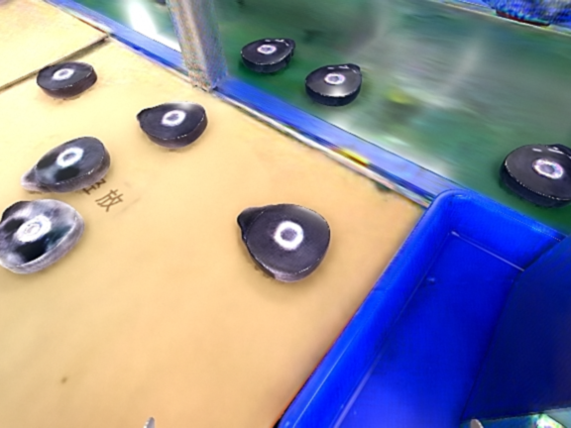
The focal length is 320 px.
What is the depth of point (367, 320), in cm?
21.6
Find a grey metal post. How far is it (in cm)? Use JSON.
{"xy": [188, 23], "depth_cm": 34.9}
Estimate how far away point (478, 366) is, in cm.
22.3
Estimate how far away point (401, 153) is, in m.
0.350
